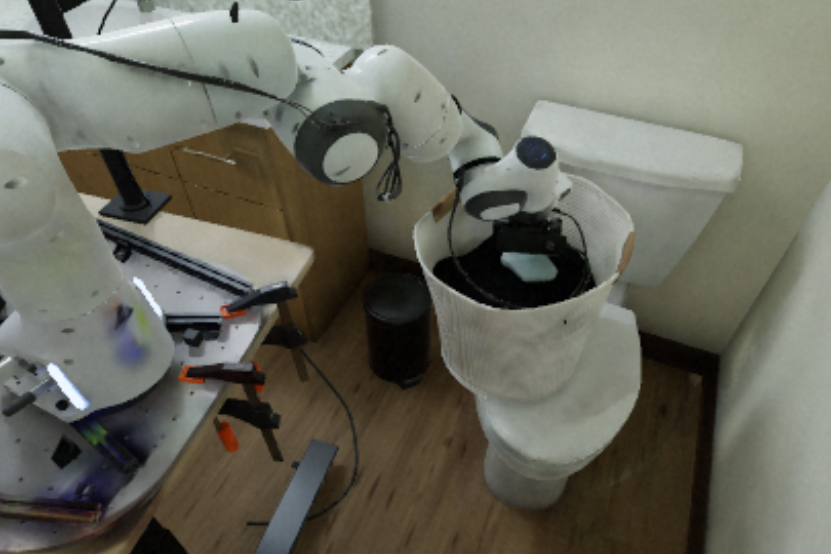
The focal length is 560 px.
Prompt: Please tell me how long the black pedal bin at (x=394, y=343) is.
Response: approx. 0.35 m

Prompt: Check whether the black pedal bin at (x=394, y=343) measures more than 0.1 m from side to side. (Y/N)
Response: Y

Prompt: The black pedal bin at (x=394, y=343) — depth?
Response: approx. 1.62 m

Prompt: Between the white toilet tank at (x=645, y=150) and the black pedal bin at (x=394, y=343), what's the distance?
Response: approx. 0.84 m

